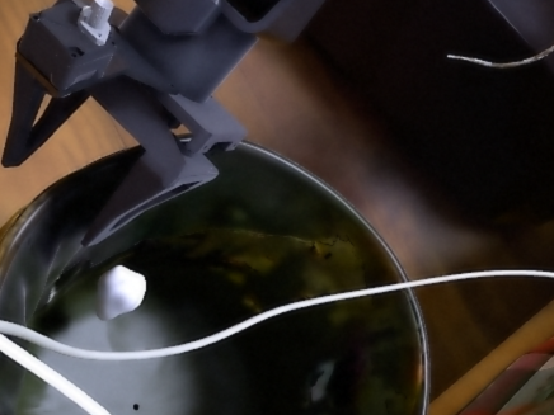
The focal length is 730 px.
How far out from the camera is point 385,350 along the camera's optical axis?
48.3 cm

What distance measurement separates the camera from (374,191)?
34.84 inches

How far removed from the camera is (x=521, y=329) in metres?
0.758

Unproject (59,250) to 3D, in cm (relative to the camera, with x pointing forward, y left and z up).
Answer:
(44.6, 12.9, -2.6)

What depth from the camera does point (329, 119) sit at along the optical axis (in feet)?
2.945

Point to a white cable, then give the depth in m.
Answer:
[33, 362], 0.200 m

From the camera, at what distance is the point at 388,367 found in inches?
18.81

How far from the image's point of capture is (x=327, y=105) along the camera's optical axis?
0.905 meters

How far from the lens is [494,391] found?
0.550 meters

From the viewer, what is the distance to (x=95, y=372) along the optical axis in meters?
0.576
